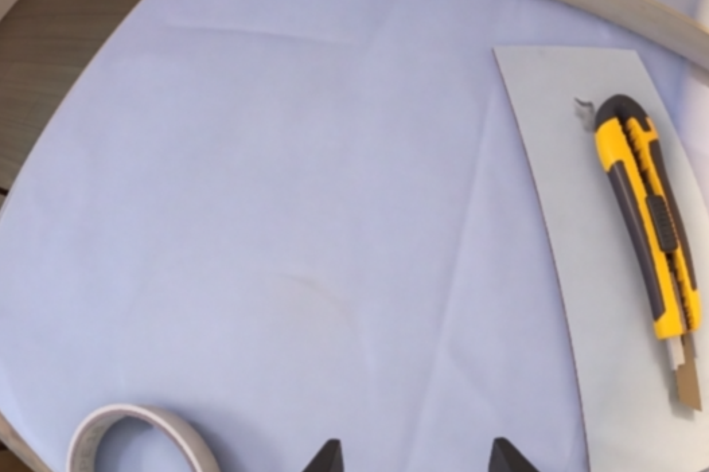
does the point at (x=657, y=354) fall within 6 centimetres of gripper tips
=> no
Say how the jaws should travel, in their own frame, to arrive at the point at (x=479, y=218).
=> 3.3 centimetres right, 3.1 centimetres up, 11.3 centimetres forward
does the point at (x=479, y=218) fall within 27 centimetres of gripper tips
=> yes
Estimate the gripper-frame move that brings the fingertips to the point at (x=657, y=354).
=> 11.8 centimetres right, 2.1 centimetres down, 6.7 centimetres forward
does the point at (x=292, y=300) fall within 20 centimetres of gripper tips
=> yes
